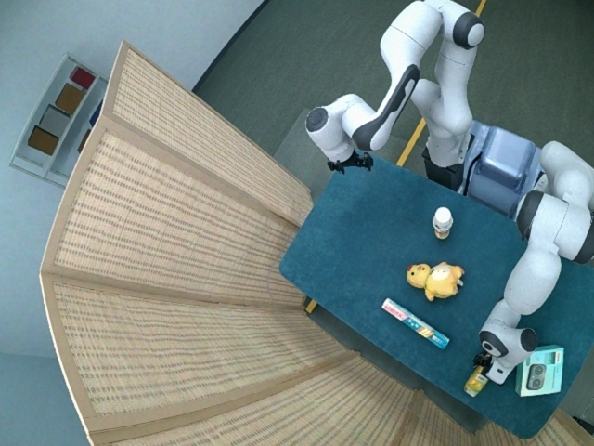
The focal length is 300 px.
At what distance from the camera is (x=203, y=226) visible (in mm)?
1137

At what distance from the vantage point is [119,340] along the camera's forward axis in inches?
26.43

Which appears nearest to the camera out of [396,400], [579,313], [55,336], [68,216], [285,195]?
[55,336]

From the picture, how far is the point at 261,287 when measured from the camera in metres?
1.582

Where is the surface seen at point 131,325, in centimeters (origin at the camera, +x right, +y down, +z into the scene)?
(-49.9, 30.9, 76.8)

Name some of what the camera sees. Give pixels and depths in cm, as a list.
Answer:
- paper cup (441, 214): 89.9 cm
- yellow plush toy (435, 282): 96.1 cm
- teal product box (545, 361): 69.4 cm

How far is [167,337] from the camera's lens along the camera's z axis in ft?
2.756

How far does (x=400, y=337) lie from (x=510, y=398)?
0.524m

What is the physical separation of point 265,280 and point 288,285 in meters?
0.251

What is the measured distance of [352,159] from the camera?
0.878 meters

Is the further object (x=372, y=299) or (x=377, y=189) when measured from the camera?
(x=377, y=189)

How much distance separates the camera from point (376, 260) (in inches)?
47.14

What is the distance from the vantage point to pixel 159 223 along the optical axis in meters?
0.965

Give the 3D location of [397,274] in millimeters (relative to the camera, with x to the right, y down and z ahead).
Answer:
(404, 207, 1139)

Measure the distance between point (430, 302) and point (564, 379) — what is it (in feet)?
2.205

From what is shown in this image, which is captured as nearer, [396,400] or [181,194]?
[181,194]

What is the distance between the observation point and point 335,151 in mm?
809

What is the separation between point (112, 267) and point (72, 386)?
0.494 metres
